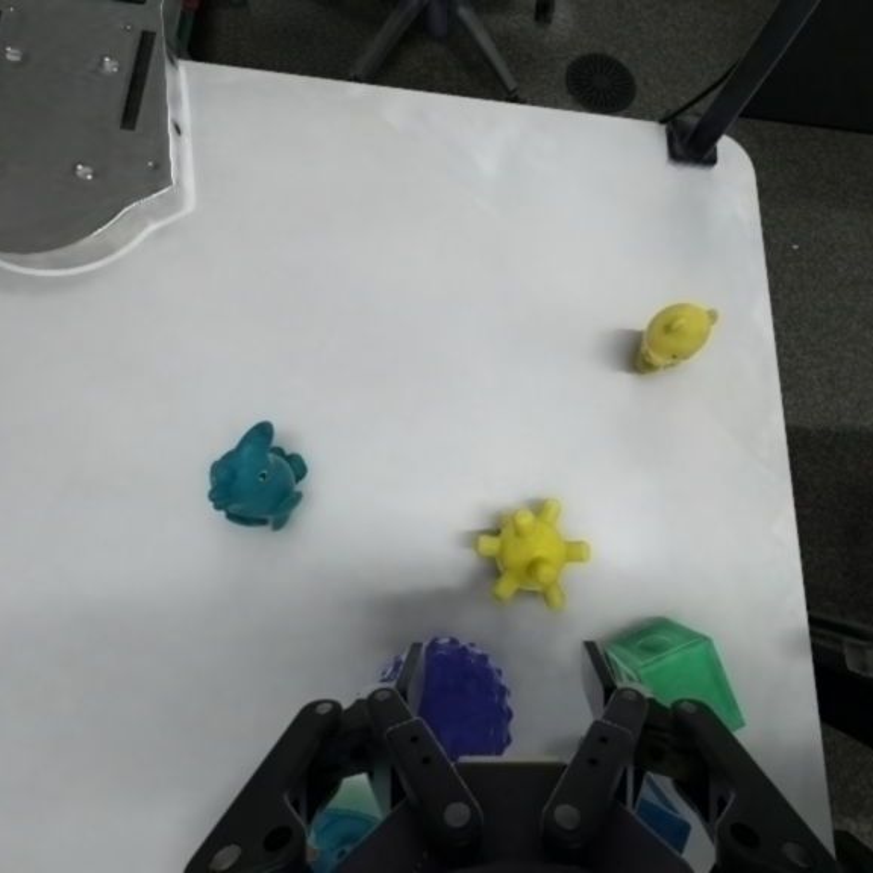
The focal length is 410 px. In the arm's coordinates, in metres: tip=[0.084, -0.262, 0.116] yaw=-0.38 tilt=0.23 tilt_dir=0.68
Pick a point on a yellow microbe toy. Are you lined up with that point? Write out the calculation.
Yellow microbe toy: at (525, 552)
Spot straight below the gripper: (484, 606)
Offset right in the picture ≈ 0.021 m
Offset up in the picture ≈ 0.042 m
Picture right, in the arm's axes = (cos(yaw), sin(yaw)) = (cos(-0.38), sin(-0.38)) = (0.929, -0.371)
Picture up, in the arm's axes = (-sin(yaw), cos(yaw)) = (0.371, 0.929)
Move = offset right × picture right + offset up × picture up = 0.021 × (0.929, -0.371) + 0.042 × (0.371, 0.929) = (0.035, 0.031) m
New position = tip + move = (0.084, -0.262) + (0.035, 0.031) = (0.119, -0.231) m
Length of the move = √(0.035² + 0.031²) = 0.047 m
Lined up (within 0.02 m)? 0.047 ≥ 0.02, so no
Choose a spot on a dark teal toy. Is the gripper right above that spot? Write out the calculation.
Dark teal toy: at (255, 482)
Spot straight below the gripper: (484, 606)
Offset right in the picture ≈ -0.141 m
Offset up in the picture ≈ 0.084 m
Picture right, in the arm's axes = (cos(yaw), sin(yaw)) = (cos(-0.38), sin(-0.38)) = (0.929, -0.371)
Picture up, in the arm's axes = (-sin(yaw), cos(yaw)) = (0.371, 0.929)
Move = offset right × picture right + offset up × picture up = -0.141 × (0.929, -0.371) + 0.084 × (0.371, 0.929) = (-0.100, 0.130) m
New position = tip + move = (0.084, -0.262) + (-0.100, 0.130) = (-0.016, -0.132) m
Length of the move = √((-0.100)² + 0.130²) = 0.164 m
Lined up (within 0.02 m)? 0.164 ≥ 0.02, so no
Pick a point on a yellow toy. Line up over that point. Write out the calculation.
Yellow toy: at (676, 325)
Spot straight below the gripper: (484, 606)
Offset right in the picture ≈ 0.118 m
Offset up in the picture ≈ 0.186 m
Picture right, in the arm's axes = (cos(yaw), sin(yaw)) = (cos(-0.38), sin(-0.38)) = (0.929, -0.371)
Picture up, in the arm's axes = (-sin(yaw), cos(yaw)) = (0.371, 0.929)
Move = offset right × picture right + offset up × picture up = 0.118 × (0.929, -0.371) + 0.186 × (0.371, 0.929) = (0.179, 0.129) m
New position = tip + move = (0.084, -0.262) + (0.179, 0.129) = (0.263, -0.133) m
Length of the move = √(0.179² + 0.129²) = 0.221 m
Lined up before the move (within 0.02 m)? 0.221 ≥ 0.02, so no
